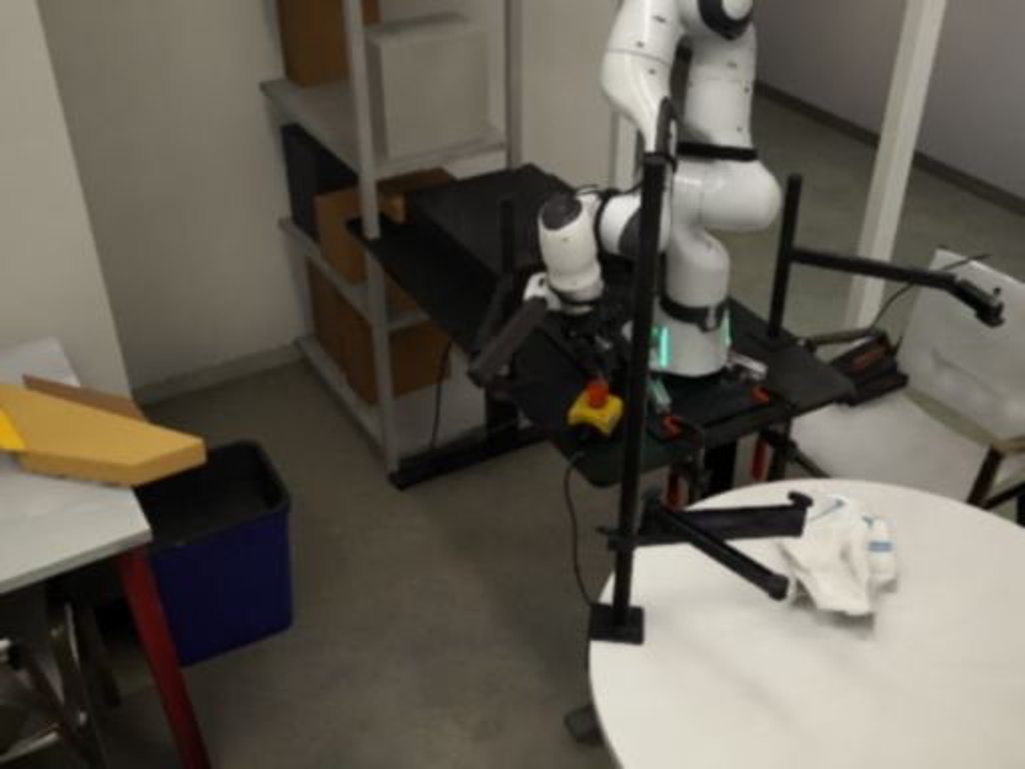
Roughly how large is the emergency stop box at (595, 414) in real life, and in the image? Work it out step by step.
True size ≈ 9.5 cm
Endpoints: (574, 402), (618, 428)
Size in the image = √((618 − 574)² + (428 − 402)²) = 51 px
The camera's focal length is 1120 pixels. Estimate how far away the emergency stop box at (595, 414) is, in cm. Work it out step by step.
Depth = focal length × true size / size in the image = 1120 × 9.5 / 51 = 208.6 cm
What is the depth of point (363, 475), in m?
3.171
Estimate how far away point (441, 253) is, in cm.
260.3
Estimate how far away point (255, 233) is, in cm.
335.9
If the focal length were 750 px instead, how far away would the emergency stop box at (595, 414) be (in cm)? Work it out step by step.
Depth = focal length × true size / size in the image = 750 × 9.5 / 51 = 139.7 cm
